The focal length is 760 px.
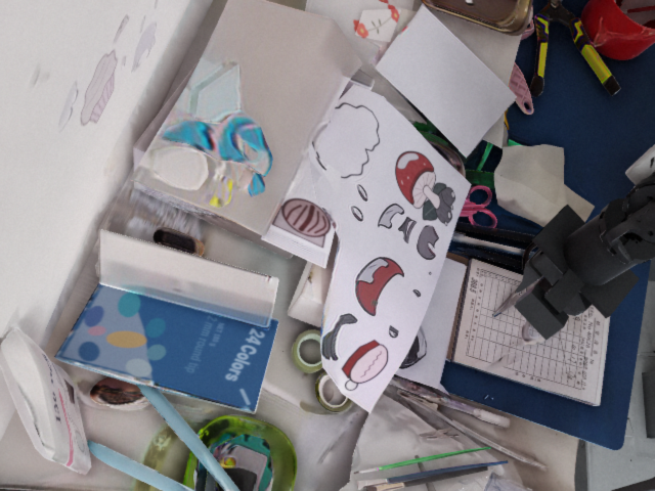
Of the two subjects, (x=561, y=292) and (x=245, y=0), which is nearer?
(x=561, y=292)

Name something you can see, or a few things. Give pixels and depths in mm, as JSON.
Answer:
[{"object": "white character sheet", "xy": [390, 252], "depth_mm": 768}, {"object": "blue white box", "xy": [125, 256], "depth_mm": 729}, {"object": "greyish-beige flat sheet", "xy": [281, 58], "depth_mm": 784}, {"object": "beige-grey irregular sheet", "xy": [544, 194], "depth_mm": 924}]

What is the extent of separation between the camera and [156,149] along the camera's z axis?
0.71 m

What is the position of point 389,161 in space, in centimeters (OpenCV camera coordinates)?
(6.4, -8.8, 79.4)

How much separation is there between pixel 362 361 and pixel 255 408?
11.4cm

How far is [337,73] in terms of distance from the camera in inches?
31.32

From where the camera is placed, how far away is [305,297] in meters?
0.73

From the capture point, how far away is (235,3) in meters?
0.79

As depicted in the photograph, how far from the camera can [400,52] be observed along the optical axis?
865 millimetres

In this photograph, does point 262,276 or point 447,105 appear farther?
point 447,105

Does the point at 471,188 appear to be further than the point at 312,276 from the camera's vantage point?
Yes

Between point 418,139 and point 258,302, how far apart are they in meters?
0.25

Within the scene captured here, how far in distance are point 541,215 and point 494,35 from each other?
0.752 feet

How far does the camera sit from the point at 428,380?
81.1 centimetres

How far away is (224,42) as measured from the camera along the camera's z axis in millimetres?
774

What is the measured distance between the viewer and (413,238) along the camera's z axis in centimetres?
79.4

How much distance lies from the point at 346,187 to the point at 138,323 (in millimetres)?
240

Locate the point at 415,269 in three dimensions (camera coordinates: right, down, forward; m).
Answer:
(0.090, 0.025, 0.785)
